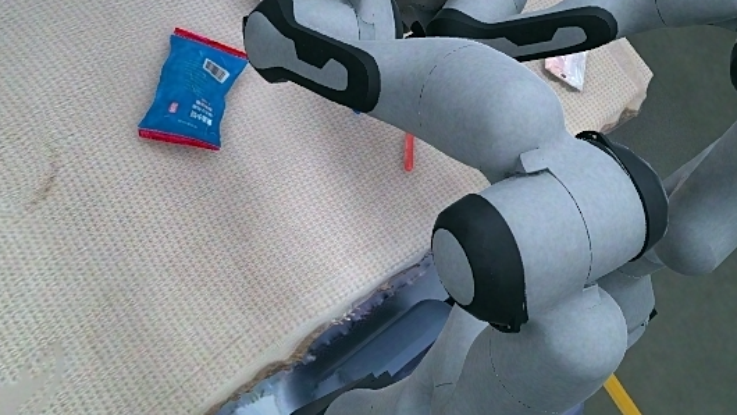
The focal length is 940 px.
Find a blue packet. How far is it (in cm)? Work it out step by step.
Pixel: (199, 67)
Opposite edges: (158, 82), (225, 104)
Size in the image = √((225 - 158)² + (104 - 82)²) = 71 px
Physical size ≈ 10.4 cm
Depth = focal length · physical size / size in the image = 940 · 10.4 / 71 = 137.7 cm
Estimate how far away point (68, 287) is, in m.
1.251
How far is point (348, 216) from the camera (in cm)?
147.7
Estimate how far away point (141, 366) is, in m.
1.247
